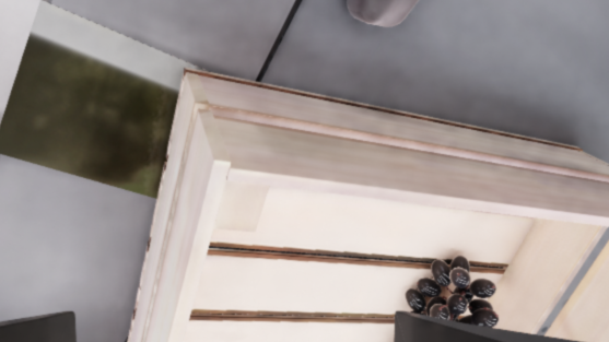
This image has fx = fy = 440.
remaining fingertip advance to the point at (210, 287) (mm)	232
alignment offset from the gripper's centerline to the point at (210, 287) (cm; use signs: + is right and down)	-3.9, 8.8
